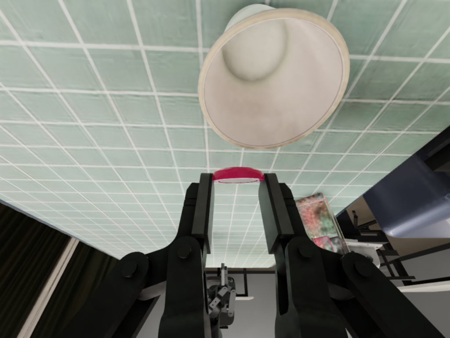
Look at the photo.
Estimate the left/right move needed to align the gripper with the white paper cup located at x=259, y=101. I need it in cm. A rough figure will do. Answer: 2 cm to the right
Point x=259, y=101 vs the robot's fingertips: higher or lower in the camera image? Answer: higher
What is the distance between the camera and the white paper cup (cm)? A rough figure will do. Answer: 14 cm
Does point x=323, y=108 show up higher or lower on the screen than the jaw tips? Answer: higher
